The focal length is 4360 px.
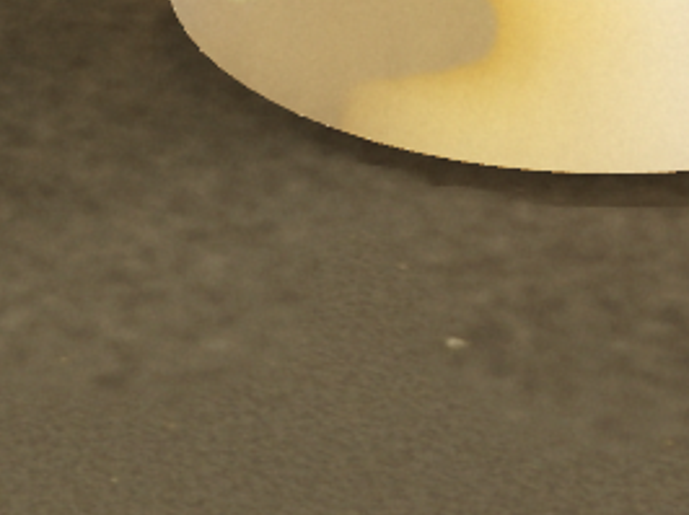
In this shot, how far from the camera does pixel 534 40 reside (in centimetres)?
44.5

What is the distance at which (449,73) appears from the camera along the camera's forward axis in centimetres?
44.9

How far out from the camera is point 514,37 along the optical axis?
445mm

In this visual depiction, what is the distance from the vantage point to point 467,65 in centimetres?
44.8
